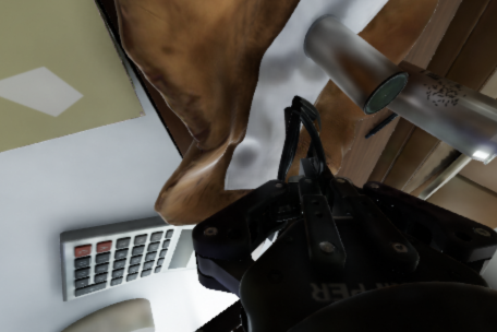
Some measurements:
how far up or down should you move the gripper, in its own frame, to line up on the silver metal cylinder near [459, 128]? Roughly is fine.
2cm up
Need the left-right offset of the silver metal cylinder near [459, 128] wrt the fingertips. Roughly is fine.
15cm right
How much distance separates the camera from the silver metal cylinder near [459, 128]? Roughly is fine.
Approx. 21cm
